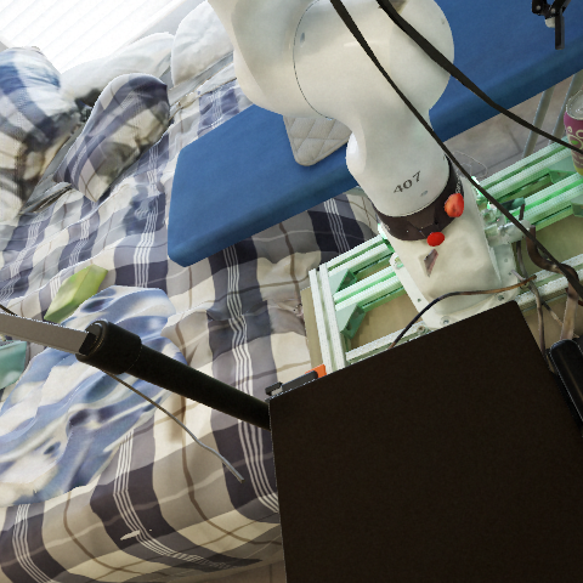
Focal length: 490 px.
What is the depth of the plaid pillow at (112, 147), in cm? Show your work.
True size: about 49.3 cm
Opposite edges: (85, 195), (154, 76)
Apparent size = sqrt((154 - 85)^2 + (195 - 76)^2) = 138 px
Depth = focal length * true size / apparent size = 490 * 49.3 / 138 = 175.1 cm
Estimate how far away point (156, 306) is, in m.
1.20
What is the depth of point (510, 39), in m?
0.81
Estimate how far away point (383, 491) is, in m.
0.45
